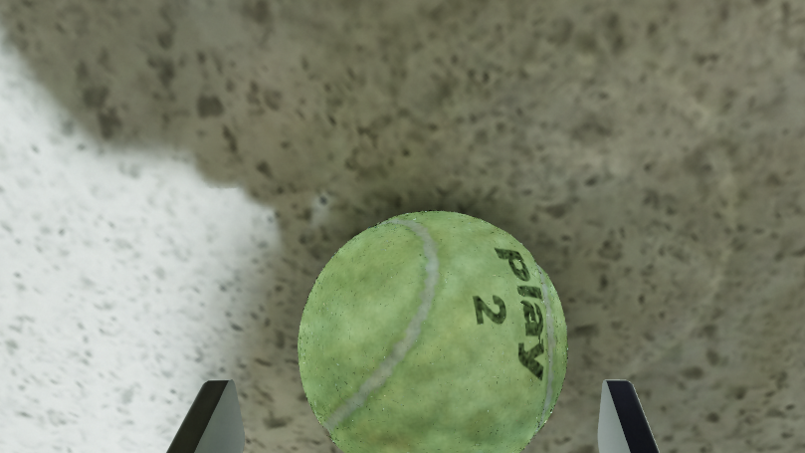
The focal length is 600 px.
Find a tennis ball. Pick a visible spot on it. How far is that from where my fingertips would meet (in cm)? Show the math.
Where the fingertips would meet: pixel (424, 376), depth: about 15.6 cm
Tennis ball: pixel (407, 334), depth: about 11.9 cm
Ahead = object depth - fingertip depth = 11.9 - 15.6 = -3.7 cm
Right of the fingertips: about -0.2 cm
Down from the fingertips: about -1.8 cm
Total distance = sqrt(ahead^2 + right^2 + down^2) = sqrt((-3.7)^2 + (-0.2)^2 + (-1.8)^2) = 4.1 cm
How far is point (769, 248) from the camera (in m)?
0.177
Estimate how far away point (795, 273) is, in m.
0.180
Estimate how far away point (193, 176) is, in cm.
16.9
